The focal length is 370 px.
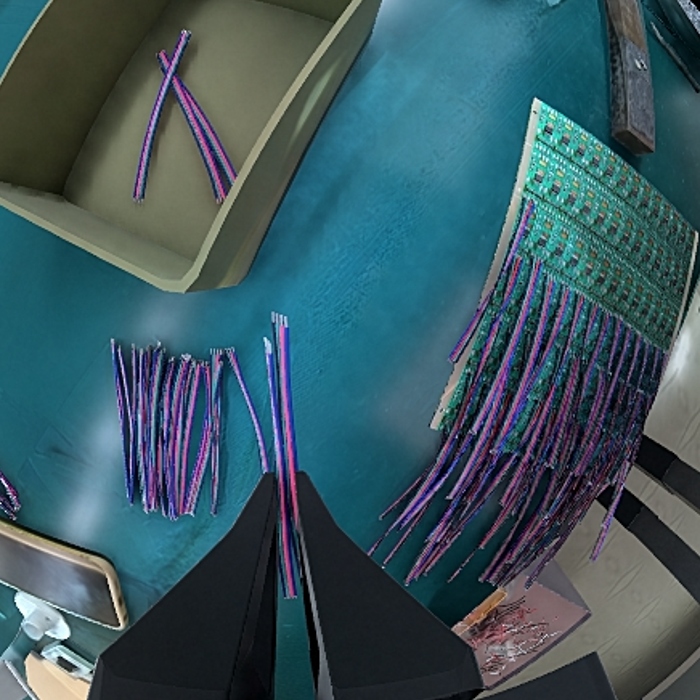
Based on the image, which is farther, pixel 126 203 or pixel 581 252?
pixel 581 252

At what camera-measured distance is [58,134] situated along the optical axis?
0.120 meters

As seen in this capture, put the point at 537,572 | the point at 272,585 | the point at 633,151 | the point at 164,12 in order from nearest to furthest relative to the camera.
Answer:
the point at 272,585
the point at 164,12
the point at 633,151
the point at 537,572

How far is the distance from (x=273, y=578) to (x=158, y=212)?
16.4 centimetres

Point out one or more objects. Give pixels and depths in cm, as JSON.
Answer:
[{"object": "phone", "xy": [95, 594], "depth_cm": 19.0}, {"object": "long rectangular bar", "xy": [628, 114], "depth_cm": 15.1}, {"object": "olive-green open box", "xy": [281, 60], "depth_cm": 14.7}, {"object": "green circuit board", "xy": [586, 362], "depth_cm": 19.3}]

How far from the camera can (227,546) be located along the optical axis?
0.062 m

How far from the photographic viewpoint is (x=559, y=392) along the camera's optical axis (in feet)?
0.645

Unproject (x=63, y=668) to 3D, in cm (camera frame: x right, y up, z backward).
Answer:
(-29.5, -35.5, -21.0)

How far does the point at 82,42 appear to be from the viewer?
96 mm

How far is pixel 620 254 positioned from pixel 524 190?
0.078 m

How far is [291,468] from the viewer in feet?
0.336

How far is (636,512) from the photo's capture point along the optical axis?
1.483ft

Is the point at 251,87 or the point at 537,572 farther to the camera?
the point at 537,572

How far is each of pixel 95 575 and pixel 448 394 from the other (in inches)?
10.51

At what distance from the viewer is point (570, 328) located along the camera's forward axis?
185mm

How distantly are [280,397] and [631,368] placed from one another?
0.221 meters

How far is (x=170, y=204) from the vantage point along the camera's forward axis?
15.6 centimetres

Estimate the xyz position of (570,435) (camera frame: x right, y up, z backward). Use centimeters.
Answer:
(13.2, -4.8, -19.2)
